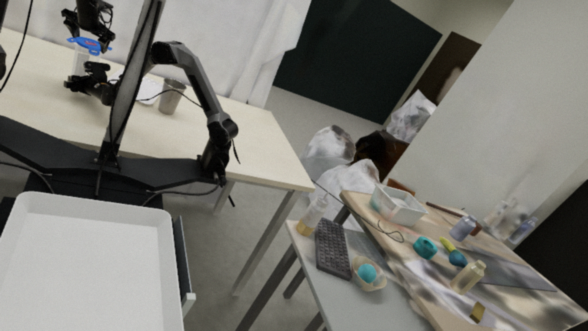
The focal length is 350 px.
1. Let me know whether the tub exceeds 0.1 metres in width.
Yes.
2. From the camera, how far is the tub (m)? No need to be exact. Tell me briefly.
The tub sits about 1.6 metres away.
